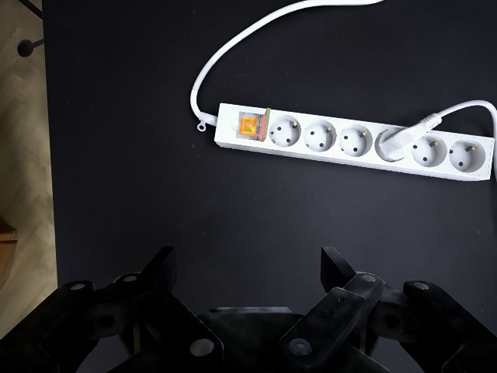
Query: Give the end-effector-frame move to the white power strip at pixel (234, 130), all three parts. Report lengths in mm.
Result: Left: 17 mm, up: 88 mm and forward: 164 mm
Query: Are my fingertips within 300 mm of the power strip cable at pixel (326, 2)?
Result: No
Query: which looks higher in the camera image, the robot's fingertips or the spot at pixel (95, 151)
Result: The spot at pixel (95, 151)
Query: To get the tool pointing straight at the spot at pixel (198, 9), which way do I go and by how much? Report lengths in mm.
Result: Left: 71 mm and up: 260 mm
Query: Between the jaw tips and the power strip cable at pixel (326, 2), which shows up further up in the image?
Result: The power strip cable at pixel (326, 2)
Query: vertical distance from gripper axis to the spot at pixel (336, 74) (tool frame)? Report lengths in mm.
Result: Up: 165 mm
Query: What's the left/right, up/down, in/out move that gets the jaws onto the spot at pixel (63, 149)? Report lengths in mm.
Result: Left: 267 mm, up: 65 mm and forward: 219 mm
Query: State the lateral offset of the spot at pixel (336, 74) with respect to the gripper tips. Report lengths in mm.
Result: Right: 119 mm
